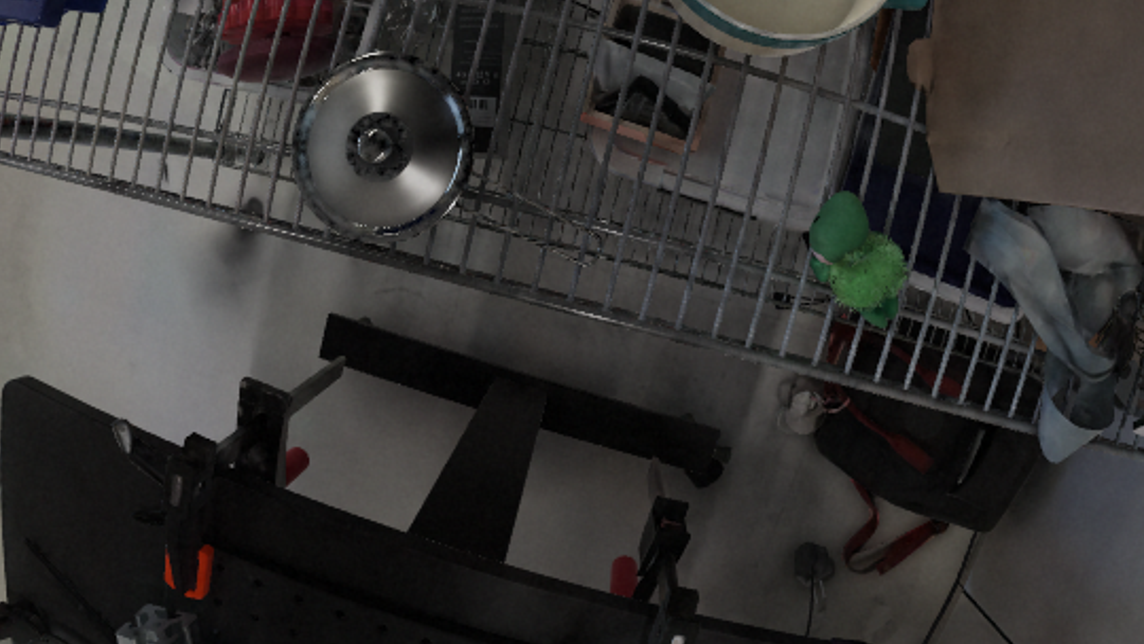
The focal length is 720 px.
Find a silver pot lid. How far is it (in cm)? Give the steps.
Location: (380, 126)
Opposite edges: (316, 213), (448, 80)
Size in pixels = √((448 - 316)² + (213 - 80)²) = 187 px
Actual size ≈ 9.6 cm
Distance = focal length × actual size / size in pixels = 720 × 9.6 / 187 = 37.0 cm
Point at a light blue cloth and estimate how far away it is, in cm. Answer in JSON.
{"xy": [1111, 242], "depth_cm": 34.0}
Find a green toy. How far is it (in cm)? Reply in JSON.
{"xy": [878, 280], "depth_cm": 34.2}
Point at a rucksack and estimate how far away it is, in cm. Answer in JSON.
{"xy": [975, 467], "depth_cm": 92.1}
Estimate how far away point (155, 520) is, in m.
0.371
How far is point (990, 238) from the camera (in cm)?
35.4
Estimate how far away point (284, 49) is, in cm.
72.2
